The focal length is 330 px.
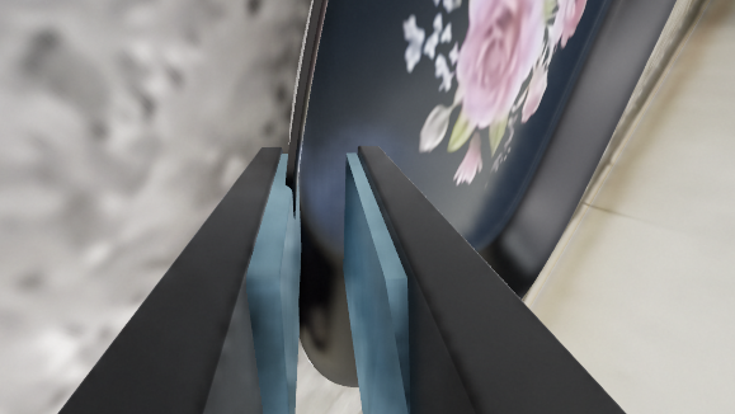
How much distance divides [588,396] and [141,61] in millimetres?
65

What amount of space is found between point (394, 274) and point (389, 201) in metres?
0.013

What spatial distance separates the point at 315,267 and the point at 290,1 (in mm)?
59

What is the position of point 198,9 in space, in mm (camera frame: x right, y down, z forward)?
(-29, -34, 51)

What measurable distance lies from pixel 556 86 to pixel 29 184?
0.211m

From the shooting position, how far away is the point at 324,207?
0.087 m

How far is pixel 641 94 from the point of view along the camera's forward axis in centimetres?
43.6

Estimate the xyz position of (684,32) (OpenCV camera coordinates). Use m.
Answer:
(0.394, -0.224, 0.480)

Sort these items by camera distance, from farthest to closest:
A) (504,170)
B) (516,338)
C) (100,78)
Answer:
(504,170)
(100,78)
(516,338)

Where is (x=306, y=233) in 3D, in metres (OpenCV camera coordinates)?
(-0.016, 0.007, 0.081)

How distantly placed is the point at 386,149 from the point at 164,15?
2.54 inches

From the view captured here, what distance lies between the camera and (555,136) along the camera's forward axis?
0.662 feet

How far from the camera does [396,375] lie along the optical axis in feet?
0.102

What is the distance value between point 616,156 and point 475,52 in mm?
369

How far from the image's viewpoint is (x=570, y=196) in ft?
0.668

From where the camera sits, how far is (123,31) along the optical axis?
1.74 inches

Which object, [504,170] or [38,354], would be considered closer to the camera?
[38,354]

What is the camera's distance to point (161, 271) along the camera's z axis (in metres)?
0.061

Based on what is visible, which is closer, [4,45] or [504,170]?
[4,45]

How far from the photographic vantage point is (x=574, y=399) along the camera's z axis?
0.020 meters

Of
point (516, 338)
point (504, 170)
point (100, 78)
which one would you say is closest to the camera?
point (516, 338)

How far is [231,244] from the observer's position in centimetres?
3.0

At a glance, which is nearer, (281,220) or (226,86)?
(281,220)
